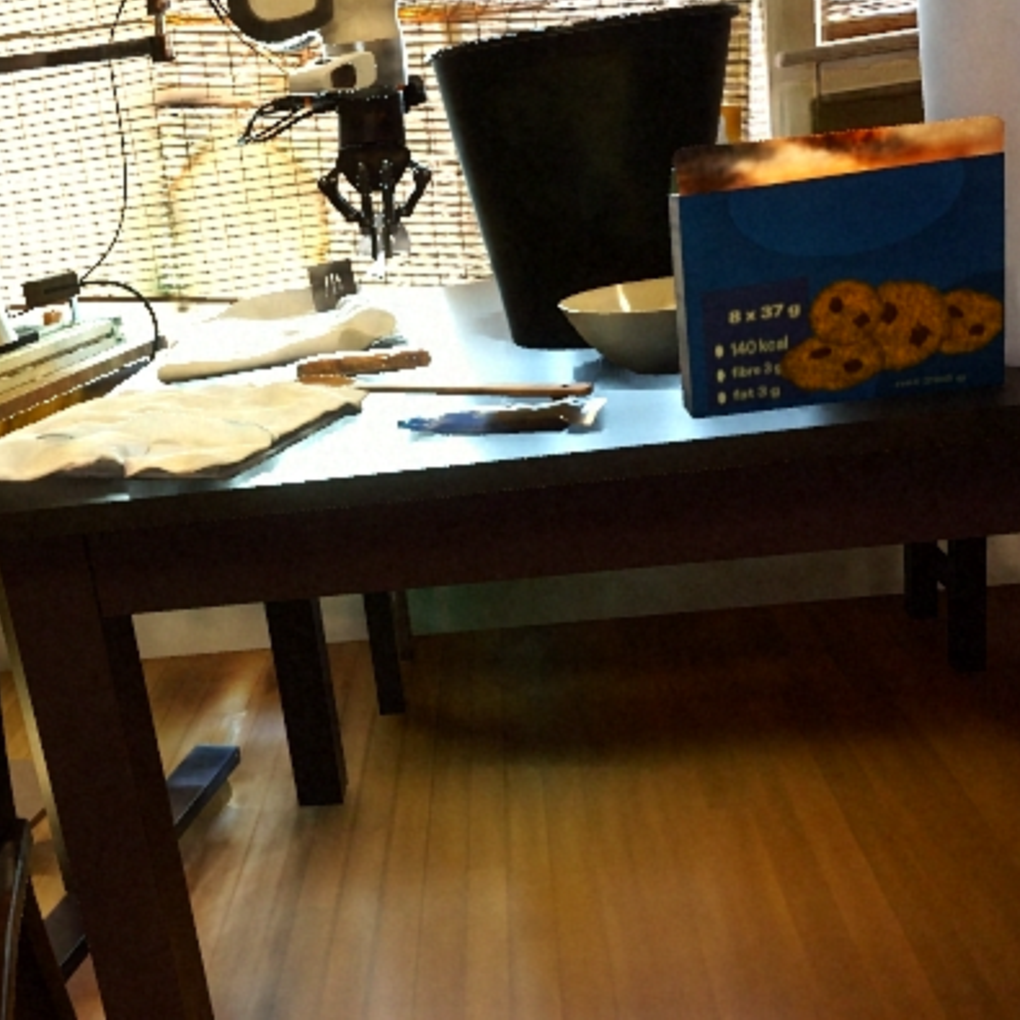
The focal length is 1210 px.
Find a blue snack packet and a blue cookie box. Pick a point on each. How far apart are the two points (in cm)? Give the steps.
Blue snack packet: pixel (497, 419), depth ≈ 82.5 cm
Blue cookie box: pixel (863, 308), depth ≈ 76.4 cm
Offset in the image plane ≈ 23.3 cm
Depth offset = 82.5 − 76.4 = 6.1 cm
Distance = √(offset in the image plane² + depth offset²) = √(23.3² + 6.1²) = 24.1 cm
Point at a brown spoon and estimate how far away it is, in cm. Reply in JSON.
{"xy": [453, 386], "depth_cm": 97.3}
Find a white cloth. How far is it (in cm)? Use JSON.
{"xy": [218, 448], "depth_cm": 82.0}
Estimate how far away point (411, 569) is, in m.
0.878
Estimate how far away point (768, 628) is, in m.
2.238
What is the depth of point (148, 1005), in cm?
101.3
